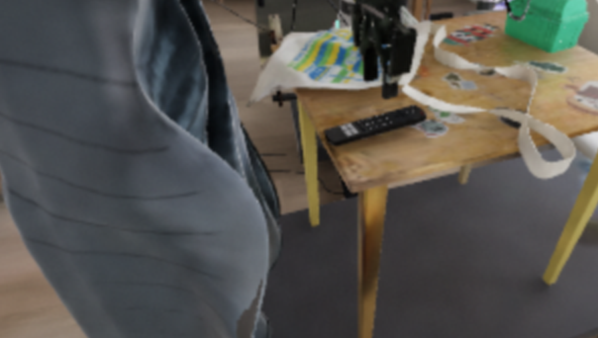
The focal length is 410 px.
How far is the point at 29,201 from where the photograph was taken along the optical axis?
528mm

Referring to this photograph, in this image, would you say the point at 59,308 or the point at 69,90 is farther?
the point at 59,308

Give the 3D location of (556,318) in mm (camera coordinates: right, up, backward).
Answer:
(597, -345, -884)

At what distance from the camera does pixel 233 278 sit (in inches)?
18.64

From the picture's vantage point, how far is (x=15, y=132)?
1.482ft

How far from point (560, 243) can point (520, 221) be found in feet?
0.81

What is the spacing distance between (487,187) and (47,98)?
1191 millimetres

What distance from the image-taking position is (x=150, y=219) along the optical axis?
0.45 m

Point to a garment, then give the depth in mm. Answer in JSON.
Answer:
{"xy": [89, 23], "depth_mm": 360}

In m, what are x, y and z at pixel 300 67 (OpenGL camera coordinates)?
(0.007, 0.187, -0.773)

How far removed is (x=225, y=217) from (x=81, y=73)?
184mm

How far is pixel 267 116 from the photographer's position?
2.54m

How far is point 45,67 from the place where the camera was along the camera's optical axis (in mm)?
390

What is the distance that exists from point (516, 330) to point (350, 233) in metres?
0.48

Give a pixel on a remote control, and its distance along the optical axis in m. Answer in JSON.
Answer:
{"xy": [344, 132], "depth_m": 0.588}

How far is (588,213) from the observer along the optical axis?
80.0cm

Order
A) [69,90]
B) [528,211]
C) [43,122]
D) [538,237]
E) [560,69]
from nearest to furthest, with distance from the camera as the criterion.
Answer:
[69,90], [43,122], [560,69], [538,237], [528,211]

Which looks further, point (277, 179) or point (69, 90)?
point (277, 179)

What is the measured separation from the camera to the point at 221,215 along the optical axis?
1.456 ft
